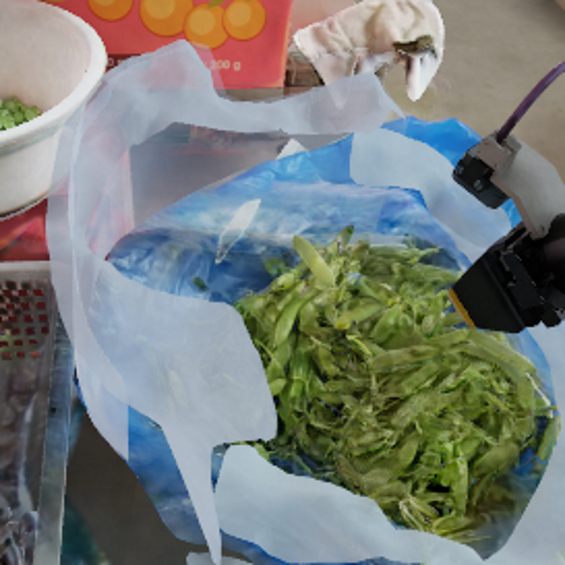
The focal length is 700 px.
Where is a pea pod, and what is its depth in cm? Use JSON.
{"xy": [383, 290], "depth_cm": 60.1}
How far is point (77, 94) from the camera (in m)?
0.561
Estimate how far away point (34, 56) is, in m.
0.689
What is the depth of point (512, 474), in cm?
54.2
